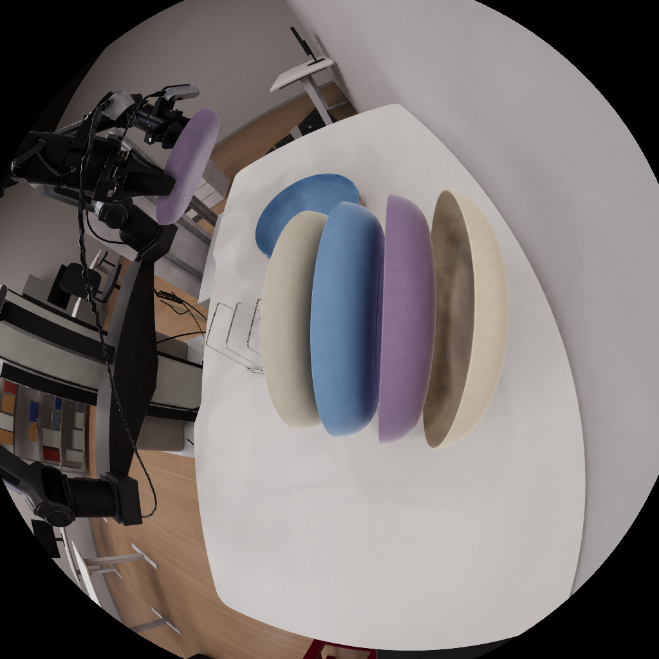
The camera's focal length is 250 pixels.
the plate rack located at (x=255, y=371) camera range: 36.8 cm
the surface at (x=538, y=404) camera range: 20.0 cm
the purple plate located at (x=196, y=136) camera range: 20.6 cm
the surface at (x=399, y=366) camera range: 10.9 cm
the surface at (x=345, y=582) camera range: 20.5 cm
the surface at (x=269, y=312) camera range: 13.6 cm
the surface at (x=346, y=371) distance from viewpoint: 12.7 cm
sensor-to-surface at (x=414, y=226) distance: 11.7 cm
